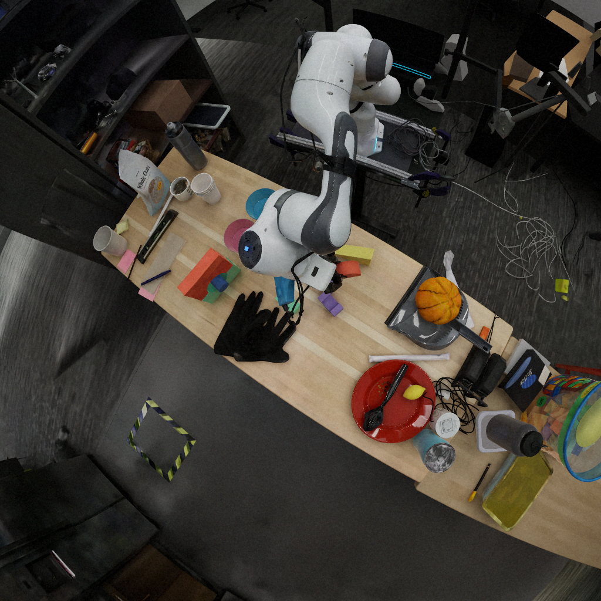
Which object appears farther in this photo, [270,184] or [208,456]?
[208,456]

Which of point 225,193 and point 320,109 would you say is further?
point 225,193

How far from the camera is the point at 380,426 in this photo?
0.853 m

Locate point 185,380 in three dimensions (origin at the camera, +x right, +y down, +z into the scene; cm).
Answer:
(-80.0, 55.5, 197.3)

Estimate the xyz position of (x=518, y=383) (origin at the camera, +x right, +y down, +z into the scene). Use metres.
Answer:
(0.680, 0.259, 0.763)

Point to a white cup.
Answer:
(112, 243)

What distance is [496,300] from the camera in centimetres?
175.5

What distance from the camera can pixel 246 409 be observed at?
1.881 m

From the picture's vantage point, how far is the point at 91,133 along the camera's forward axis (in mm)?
1046

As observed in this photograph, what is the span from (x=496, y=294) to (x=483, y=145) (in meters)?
1.078

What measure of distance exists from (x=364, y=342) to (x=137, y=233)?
0.949m

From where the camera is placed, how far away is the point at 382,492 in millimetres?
1661

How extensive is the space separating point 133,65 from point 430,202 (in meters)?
2.081

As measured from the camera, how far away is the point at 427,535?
5.075ft

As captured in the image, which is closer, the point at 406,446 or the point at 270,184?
the point at 406,446

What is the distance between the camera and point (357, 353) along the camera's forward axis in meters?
0.909

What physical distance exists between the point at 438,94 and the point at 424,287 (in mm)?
1025

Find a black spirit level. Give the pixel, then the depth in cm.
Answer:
(145, 249), 105.2 cm

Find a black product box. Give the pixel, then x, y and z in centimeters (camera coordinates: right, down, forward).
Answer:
(522, 383), at (69.4, 26.0, 76.1)

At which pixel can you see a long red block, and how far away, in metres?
(192, 283), 0.813 metres

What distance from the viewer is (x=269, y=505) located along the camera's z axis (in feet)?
5.768

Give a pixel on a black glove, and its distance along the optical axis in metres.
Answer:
(243, 316), 0.963 metres
